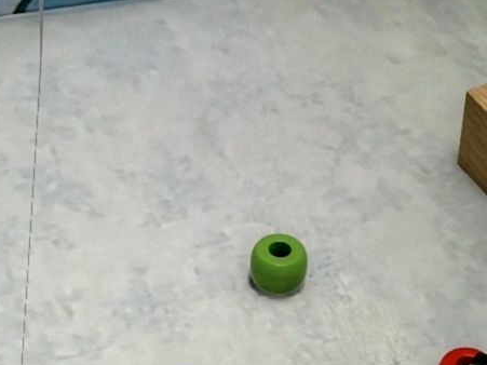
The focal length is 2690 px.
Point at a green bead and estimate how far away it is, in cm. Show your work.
Location: (272, 266)
Edge pixels: (278, 233), (278, 294)
Size in the image = 294 - 233 = 61 px
Real size ≈ 3.1 cm
Distance = focal length · real size / size in the image = 2690 · 3.1 / 61 = 136.7 cm
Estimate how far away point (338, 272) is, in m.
1.34
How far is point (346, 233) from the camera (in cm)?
136.6
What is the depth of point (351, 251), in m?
1.36
